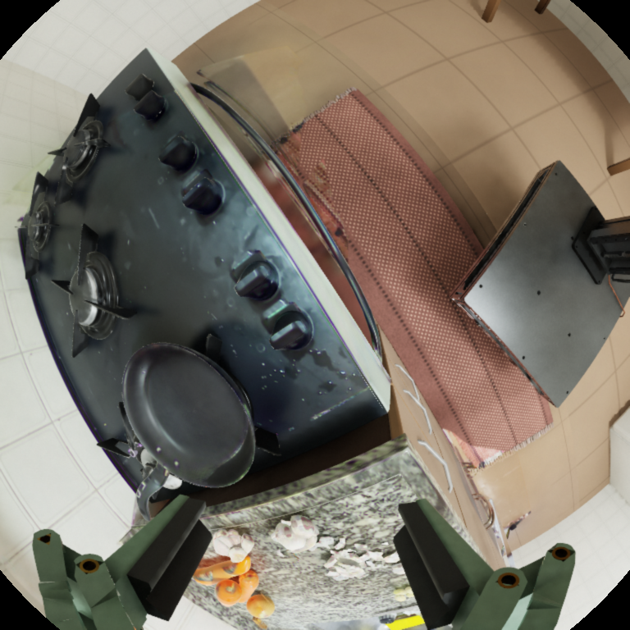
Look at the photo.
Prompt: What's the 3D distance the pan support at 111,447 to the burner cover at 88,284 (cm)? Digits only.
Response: 28.5

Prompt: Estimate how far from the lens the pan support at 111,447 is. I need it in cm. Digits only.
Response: 36.4

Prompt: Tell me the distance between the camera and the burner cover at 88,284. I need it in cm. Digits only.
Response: 31.9

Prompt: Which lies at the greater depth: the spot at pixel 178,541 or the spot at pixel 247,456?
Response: spot at pixel 247,456

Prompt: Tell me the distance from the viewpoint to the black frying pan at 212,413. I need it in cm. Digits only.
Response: 29.1

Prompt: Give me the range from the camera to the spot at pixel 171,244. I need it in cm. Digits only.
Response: 31.4

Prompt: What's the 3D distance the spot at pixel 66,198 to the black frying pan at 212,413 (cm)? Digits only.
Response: 46.7

